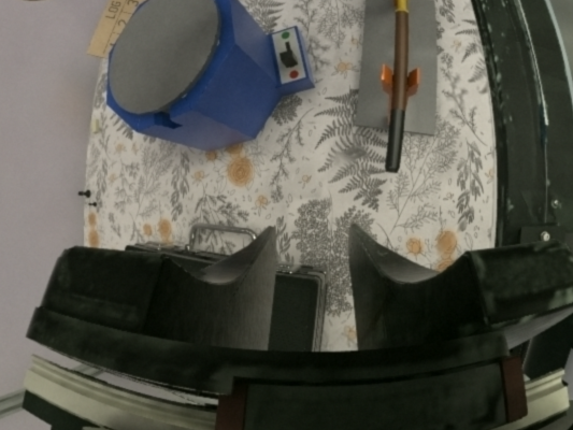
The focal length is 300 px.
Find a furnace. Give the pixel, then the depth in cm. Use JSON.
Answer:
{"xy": [244, 92], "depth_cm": 31.2}

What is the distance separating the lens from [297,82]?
349 mm

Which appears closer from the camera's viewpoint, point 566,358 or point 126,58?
point 566,358

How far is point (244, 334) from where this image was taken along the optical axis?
0.08 metres

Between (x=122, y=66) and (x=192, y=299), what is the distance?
350mm

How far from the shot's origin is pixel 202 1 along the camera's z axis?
24.8 cm

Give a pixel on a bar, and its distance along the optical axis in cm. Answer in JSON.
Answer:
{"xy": [397, 139], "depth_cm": 21.6}

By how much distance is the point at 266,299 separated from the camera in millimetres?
119

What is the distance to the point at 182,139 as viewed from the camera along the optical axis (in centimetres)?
34.2

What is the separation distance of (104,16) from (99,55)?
80 mm

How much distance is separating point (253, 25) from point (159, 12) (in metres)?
0.11

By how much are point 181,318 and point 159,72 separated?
0.30m

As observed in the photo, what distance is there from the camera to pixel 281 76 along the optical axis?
0.35 meters

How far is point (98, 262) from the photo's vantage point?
3.7 cm

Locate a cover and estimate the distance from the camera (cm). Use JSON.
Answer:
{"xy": [156, 31], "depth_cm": 26.8}

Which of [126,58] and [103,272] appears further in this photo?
[126,58]

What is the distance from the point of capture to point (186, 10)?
10.02 inches

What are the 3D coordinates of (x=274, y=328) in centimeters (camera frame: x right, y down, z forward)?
(-1.3, 13.3, 33.8)

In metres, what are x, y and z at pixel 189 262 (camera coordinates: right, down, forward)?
(-0.123, 0.063, 0.370)

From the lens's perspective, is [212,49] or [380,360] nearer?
[380,360]
